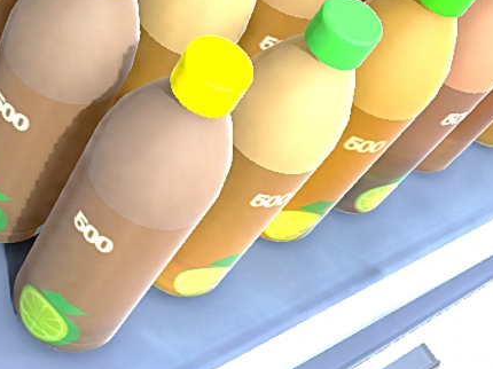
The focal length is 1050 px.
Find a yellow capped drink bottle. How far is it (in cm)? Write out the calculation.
Position in the image: (153, 202)
Edges: (78, 160), (196, 224)
Apparent size = √((196 - 78)² + (224 - 160)²) = 134 px
True size ≈ 6.2 cm
Distance = focal length × true size / apparent size = 1050 × 6.2 / 134 = 48.6 cm
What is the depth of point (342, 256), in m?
0.67
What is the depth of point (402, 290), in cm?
69.0
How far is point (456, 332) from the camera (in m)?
2.48
